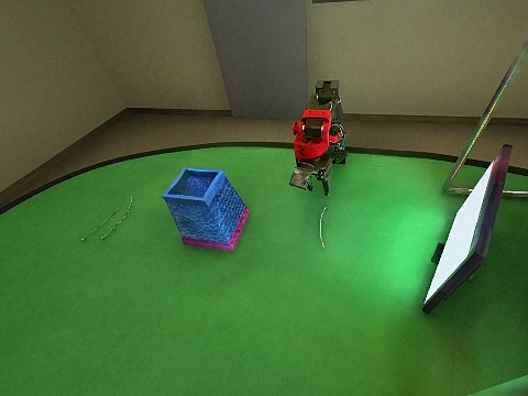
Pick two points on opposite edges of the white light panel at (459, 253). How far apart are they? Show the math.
Real size ≈ 24.0 cm
Edges: (423, 311), (504, 182)
Size in the image = √((504 - 423)² + (311 - 182)²) = 152 px
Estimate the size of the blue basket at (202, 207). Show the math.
Real size ≈ 19.5 cm
Edges: (166, 202), (248, 213)
Size in the image = √((248 - 166)² + (213 - 202)²) = 83 px
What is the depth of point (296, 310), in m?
0.437
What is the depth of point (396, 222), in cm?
55.8
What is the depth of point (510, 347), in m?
0.373
